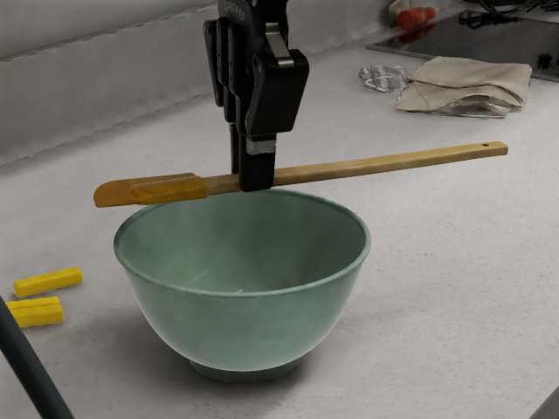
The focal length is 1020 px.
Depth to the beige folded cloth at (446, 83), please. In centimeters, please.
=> approximately 124.3 centimeters
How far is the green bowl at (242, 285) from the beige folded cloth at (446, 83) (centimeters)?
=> approximately 59.3 centimeters
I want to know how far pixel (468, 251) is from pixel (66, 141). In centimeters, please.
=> approximately 46.6 centimeters
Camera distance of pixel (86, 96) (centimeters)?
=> approximately 111.0 centimeters
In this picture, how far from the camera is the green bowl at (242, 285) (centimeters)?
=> approximately 73.8 centimeters
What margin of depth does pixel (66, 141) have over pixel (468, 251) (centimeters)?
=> approximately 24.4 centimeters
